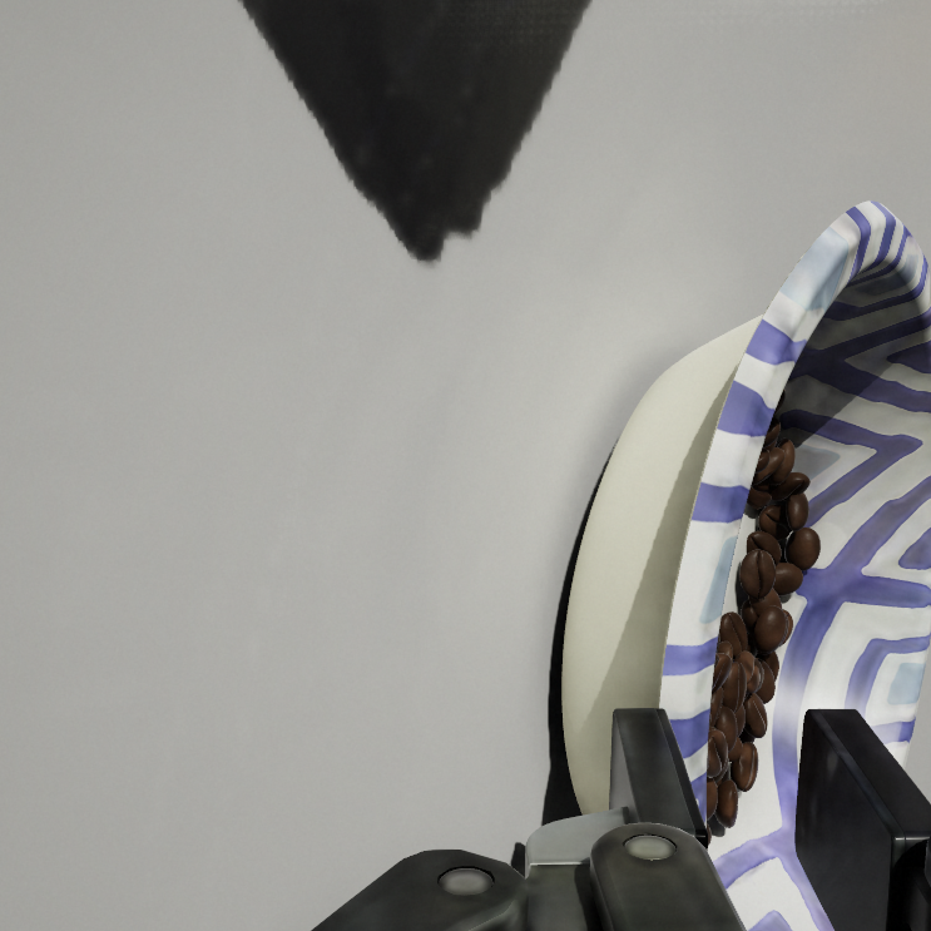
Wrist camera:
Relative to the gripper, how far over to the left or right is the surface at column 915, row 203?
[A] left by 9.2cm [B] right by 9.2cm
[B] right by 9.2cm
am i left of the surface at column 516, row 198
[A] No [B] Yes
[A] No
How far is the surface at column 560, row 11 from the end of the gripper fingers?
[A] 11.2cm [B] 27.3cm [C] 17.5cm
[A] 11.2cm
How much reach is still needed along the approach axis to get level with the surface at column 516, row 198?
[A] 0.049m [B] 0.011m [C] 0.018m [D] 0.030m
[D] 0.030m
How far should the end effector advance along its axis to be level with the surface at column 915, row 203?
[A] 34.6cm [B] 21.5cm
[B] 21.5cm
